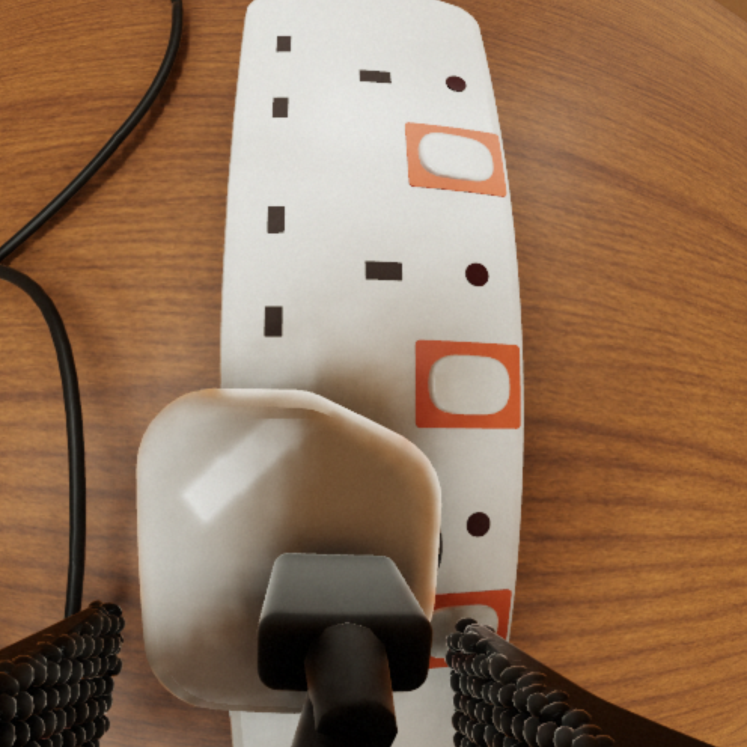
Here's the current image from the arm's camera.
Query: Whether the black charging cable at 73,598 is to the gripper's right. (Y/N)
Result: N.
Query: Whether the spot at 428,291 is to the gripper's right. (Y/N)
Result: Y.
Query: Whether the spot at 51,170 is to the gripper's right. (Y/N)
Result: N.
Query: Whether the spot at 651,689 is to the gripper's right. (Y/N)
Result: Y.
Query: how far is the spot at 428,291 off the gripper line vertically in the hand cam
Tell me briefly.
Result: Should be 6.2 centimetres up.
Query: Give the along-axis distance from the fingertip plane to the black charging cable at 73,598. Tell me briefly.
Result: Something like 1.4 centimetres.
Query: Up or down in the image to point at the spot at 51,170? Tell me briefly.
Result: Direction: up.
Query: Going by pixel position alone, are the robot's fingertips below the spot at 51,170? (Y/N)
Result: Y.
